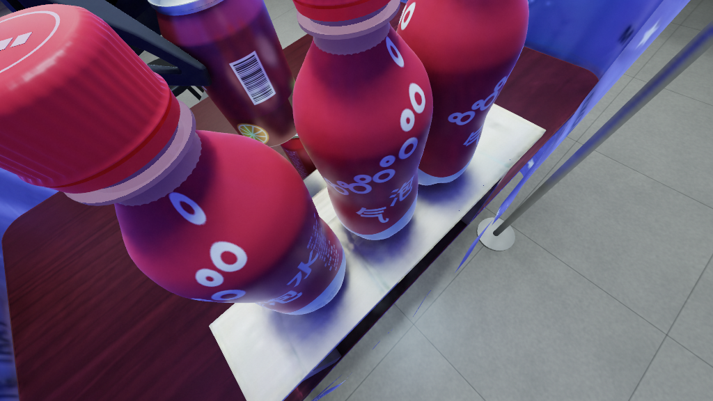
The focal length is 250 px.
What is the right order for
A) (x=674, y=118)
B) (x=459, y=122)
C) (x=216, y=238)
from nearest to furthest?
(x=216, y=238), (x=459, y=122), (x=674, y=118)

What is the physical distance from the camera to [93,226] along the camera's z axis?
447 mm

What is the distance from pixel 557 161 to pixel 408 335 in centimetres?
107.9

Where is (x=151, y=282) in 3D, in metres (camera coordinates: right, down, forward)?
(-0.316, 0.126, 0.383)

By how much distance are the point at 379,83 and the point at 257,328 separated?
16.9cm

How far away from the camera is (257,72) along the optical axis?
0.164 m

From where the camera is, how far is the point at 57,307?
0.384 m

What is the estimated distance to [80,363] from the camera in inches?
13.44

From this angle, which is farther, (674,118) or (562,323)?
(674,118)

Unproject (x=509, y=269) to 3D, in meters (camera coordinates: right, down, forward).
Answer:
(0.620, 0.281, 1.007)

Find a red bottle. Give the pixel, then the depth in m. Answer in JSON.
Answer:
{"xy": [216, 190], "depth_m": 0.063}

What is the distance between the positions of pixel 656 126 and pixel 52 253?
2197 millimetres

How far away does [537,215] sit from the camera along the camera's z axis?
3.587ft

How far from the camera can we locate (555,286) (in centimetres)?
95.9

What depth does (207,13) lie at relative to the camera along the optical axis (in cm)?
13.3

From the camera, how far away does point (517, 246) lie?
104.5 centimetres

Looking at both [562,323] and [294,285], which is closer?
[294,285]

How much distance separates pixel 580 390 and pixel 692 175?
1078 millimetres
